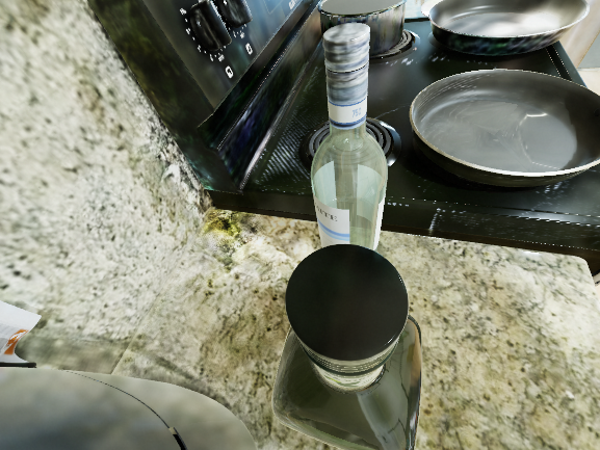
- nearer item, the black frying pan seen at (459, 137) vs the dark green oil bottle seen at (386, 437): the dark green oil bottle
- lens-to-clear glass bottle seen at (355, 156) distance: 22.4 centimeters
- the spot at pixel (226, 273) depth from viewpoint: 43.6 centimeters
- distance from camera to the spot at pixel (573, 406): 27.1 centimeters
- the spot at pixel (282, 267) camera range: 42.7 centimeters
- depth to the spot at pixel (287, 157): 51.2 centimeters
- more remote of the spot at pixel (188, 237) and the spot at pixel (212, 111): the spot at pixel (188, 237)
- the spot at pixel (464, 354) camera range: 31.4 centimeters
